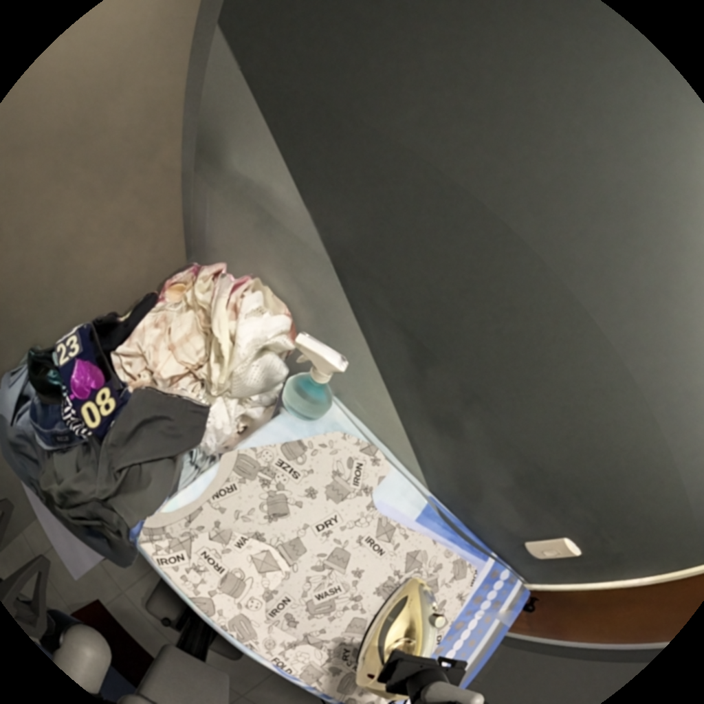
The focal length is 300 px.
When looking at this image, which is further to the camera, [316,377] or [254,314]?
[254,314]

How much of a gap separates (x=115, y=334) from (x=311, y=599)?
67.1 cm

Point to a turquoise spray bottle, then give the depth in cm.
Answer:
(311, 403), 50.2 cm

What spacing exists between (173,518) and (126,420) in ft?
0.72

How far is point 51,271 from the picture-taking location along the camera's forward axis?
386mm

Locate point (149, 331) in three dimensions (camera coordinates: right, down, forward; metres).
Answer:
(-0.439, -0.044, 0.540)

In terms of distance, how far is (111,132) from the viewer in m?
0.30

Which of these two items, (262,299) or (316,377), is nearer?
(316,377)

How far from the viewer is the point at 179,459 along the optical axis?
534mm

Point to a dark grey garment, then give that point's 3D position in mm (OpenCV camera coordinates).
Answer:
(107, 517), at (-485, 328, 381)

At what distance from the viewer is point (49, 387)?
0.38 metres

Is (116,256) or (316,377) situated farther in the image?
(116,256)

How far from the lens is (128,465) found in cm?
42.6

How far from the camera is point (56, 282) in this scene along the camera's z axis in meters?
0.41

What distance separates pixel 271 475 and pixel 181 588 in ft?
0.92

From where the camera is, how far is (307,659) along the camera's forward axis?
33.0 cm

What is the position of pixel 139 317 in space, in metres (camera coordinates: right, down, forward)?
(-0.499, -0.080, 0.572)

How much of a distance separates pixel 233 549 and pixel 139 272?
0.70 meters

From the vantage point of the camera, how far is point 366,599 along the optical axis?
0.43 metres
